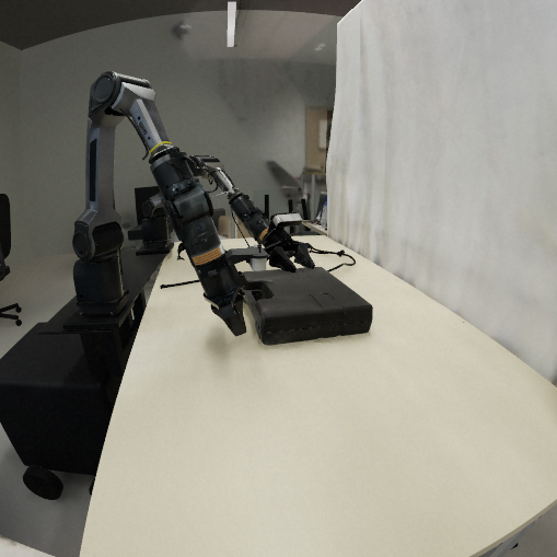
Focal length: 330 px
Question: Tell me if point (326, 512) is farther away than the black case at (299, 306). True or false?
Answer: false

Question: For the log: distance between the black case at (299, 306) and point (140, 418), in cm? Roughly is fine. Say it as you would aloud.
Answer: thirty-three centimetres

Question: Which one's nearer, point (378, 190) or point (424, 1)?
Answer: point (424, 1)

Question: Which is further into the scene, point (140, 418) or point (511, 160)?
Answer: point (511, 160)

